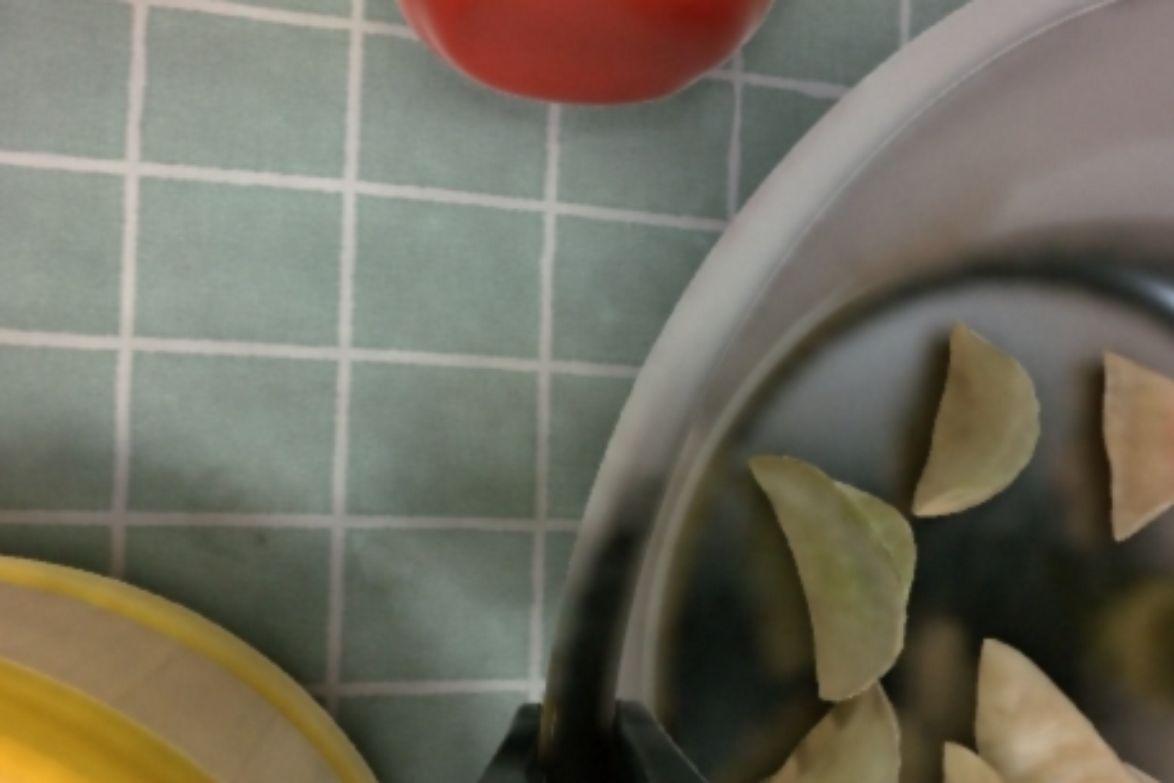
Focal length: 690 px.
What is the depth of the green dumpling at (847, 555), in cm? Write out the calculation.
Real span ≈ 4.5 cm
Opposite edges: (822, 471), (883, 674)
Span in the image = √((883 - 822)² + (674 - 471)²) = 212 px
Distance = focal length × real span / span in the image = 690 × 4.5 / 212 = 14.6 cm
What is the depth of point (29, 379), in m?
0.15
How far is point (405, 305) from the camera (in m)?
0.16
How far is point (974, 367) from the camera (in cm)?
16.8
